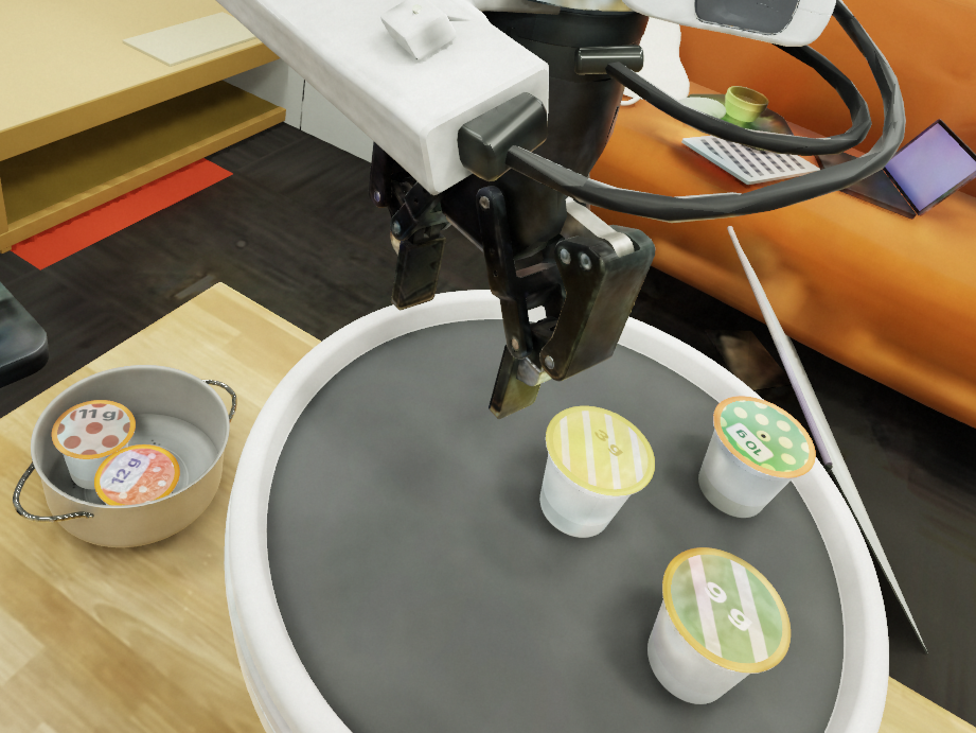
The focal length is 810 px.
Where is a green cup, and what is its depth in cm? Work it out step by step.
Position in the image: (738, 108)
Endpoints: (725, 94), (762, 113)
Apparent size = √((762 - 725)² + (113 - 94)²) = 42 px
Real size ≈ 10.0 cm
Distance = focal length × real size / apparent size = 810 × 10.0 / 42 = 192.9 cm
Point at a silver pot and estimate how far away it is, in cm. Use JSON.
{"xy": [177, 428], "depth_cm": 60.7}
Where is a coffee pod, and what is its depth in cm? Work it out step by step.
Position in the image: (589, 441)
Endpoints: (542, 511), (628, 421)
Apparent size = √((628 - 542)² + (511 - 421)²) = 124 px
Real size ≈ 5.9 cm
Distance = focal length × real size / apparent size = 810 × 5.9 / 124 = 38.5 cm
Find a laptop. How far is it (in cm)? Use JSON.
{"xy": [937, 157], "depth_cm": 183.3}
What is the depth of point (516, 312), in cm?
30.8
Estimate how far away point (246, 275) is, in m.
1.892
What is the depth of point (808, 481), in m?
0.426
